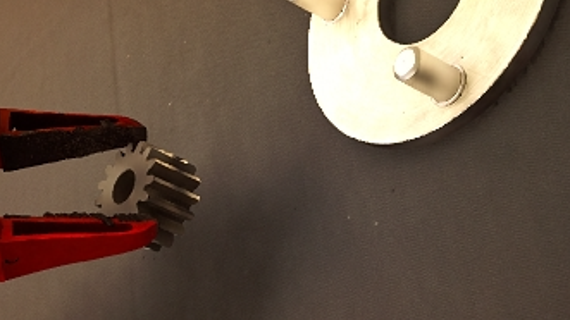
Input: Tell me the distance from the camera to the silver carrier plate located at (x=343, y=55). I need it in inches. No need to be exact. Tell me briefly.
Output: 22 inches.
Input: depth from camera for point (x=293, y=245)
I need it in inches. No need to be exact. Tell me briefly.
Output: It's roughly 22 inches from the lens.
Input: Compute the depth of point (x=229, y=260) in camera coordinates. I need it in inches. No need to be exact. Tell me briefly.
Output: Roughly 23 inches.
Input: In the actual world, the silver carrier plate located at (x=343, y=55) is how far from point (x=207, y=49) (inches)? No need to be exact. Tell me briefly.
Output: Estimated: 5 inches.
